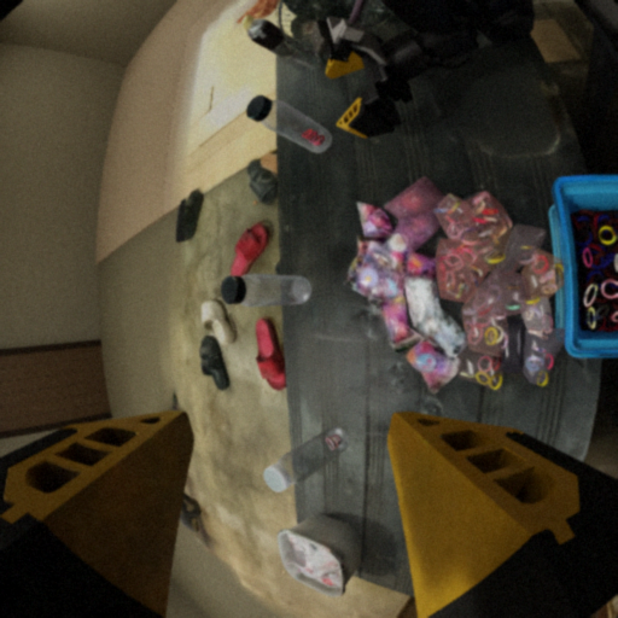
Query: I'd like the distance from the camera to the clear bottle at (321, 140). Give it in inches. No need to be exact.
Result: About 16 in
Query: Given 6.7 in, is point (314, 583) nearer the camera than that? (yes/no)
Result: No
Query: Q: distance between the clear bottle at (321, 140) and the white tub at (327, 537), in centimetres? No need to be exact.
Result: About 64 cm
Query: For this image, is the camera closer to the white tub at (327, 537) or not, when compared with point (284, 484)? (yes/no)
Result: No
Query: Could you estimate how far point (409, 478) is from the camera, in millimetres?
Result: About 68 mm
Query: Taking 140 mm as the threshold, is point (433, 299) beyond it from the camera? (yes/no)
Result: Yes
